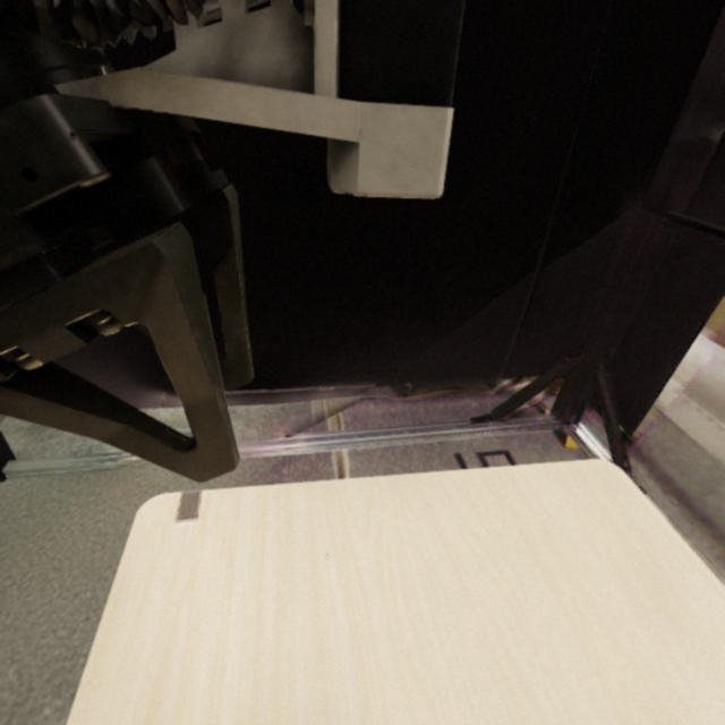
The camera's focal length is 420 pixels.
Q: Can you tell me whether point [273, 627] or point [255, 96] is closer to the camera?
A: Point [255, 96] is nearer.
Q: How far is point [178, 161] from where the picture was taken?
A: 4.4 in or so.
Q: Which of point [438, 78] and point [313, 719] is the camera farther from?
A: I'd go with point [313, 719].
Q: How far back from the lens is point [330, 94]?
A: It's roughly 3.9 in from the lens.
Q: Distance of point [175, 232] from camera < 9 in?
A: Yes.
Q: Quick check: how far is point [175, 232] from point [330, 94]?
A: About 1.9 in.
